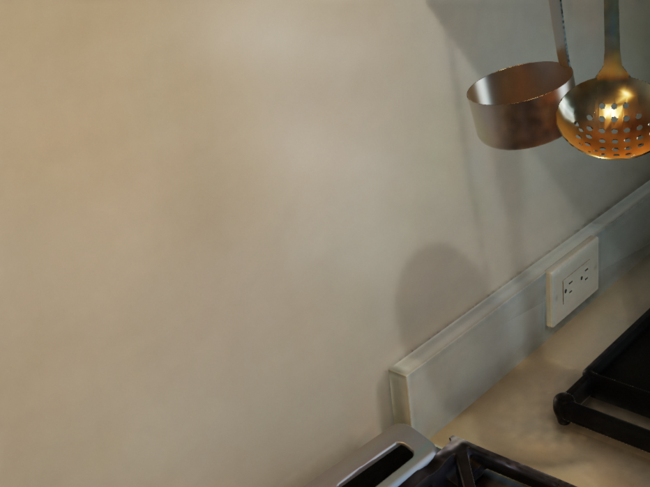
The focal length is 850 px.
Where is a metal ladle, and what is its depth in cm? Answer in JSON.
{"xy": [503, 109], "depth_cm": 55.9}
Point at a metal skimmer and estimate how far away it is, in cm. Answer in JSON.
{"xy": [640, 95], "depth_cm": 56.5}
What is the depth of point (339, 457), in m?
0.824
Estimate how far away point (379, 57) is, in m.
0.748
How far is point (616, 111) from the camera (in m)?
0.570
